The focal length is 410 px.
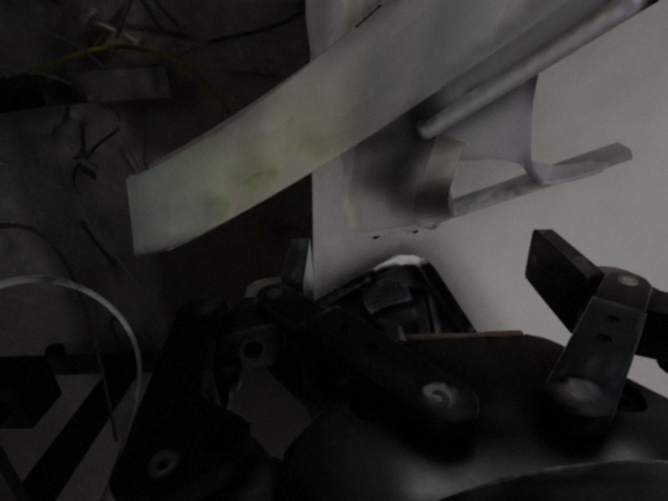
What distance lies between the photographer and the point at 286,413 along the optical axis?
146.0 cm

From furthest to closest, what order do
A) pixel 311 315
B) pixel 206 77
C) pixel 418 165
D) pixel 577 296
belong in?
pixel 206 77 > pixel 418 165 > pixel 577 296 > pixel 311 315

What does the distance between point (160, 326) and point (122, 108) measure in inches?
26.33

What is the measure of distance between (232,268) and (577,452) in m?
1.193

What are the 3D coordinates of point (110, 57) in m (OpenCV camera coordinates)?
(-0.536, -0.463, 0.976)

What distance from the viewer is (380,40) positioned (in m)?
0.152

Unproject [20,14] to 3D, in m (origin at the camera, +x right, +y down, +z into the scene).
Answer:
(-0.726, -0.547, 0.942)

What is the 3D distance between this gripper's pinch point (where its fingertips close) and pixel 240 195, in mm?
78

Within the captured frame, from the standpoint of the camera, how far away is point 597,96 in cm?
25.7

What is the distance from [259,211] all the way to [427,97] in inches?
39.15

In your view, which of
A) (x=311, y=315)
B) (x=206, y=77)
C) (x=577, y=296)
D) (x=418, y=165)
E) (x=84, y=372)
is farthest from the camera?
(x=84, y=372)

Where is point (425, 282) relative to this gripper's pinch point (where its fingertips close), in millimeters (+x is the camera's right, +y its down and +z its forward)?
(37, 28, 141)

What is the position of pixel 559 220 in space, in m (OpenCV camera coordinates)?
(0.163, -0.022, 0.293)

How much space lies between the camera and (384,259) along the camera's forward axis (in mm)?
311

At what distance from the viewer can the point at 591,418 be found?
0.069 meters

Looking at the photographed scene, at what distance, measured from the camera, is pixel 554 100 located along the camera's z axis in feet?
0.851

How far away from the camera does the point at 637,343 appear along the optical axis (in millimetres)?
86

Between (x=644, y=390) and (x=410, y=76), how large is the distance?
0.414 feet

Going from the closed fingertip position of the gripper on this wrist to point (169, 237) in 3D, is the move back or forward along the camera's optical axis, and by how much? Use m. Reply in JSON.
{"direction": "forward", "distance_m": 0.022}

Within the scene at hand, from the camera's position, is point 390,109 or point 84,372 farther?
point 84,372

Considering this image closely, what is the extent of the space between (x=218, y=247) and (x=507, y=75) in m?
1.101

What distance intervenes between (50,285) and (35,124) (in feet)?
1.614

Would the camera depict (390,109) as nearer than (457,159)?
Yes

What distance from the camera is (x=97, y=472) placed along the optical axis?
64.03 inches

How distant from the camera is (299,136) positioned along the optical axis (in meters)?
0.167

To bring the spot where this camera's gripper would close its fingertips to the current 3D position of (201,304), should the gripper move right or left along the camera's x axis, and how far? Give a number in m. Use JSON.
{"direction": "left", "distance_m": 0.071}

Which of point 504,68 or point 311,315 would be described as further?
point 504,68
